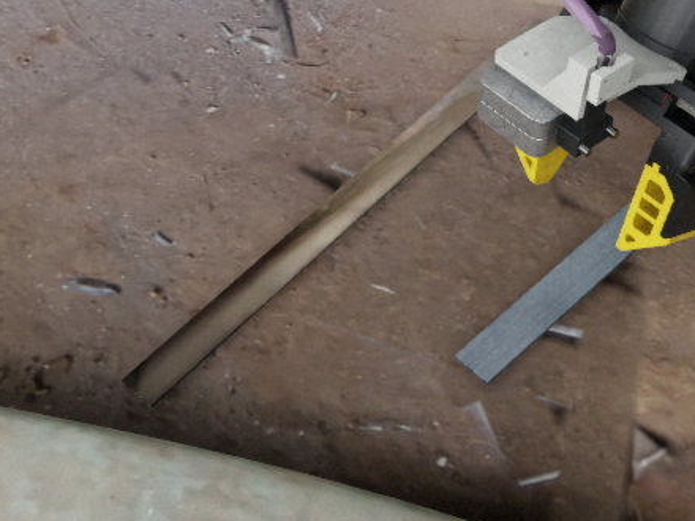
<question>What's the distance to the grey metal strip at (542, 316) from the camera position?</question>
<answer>Around 0.627 meters.</answer>
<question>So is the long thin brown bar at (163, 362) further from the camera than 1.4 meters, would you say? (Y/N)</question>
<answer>N.</answer>
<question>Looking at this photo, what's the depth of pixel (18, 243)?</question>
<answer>Around 0.659 meters.</answer>
